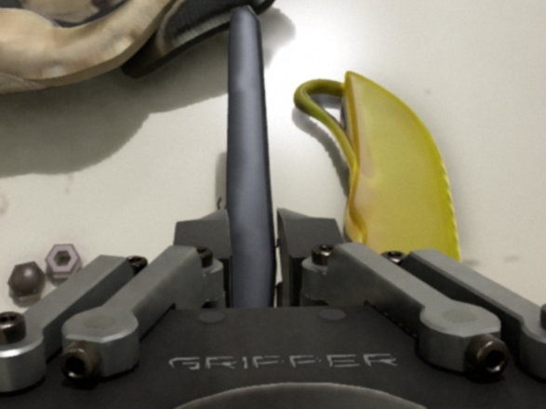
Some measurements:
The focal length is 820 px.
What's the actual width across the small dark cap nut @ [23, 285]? 0.011 metres
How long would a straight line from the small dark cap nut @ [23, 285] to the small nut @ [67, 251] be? 0.017 metres
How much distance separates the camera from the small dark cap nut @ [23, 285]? 0.260 metres
